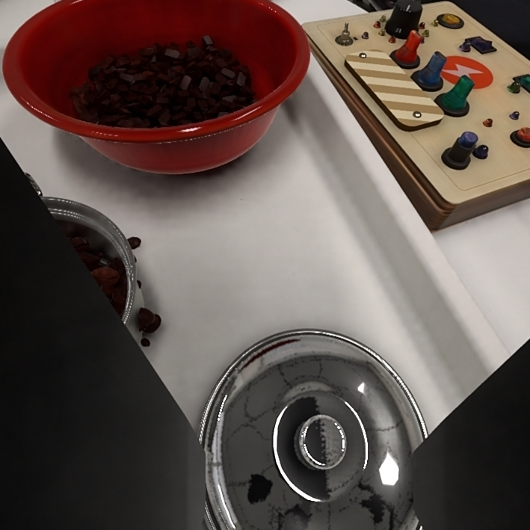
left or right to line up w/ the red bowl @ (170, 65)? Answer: left
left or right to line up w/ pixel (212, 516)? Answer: left
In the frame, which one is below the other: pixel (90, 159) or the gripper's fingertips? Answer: the gripper's fingertips
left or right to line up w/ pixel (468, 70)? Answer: right
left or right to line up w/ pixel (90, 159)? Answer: left
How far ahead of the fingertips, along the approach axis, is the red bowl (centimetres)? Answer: about 17.9 cm
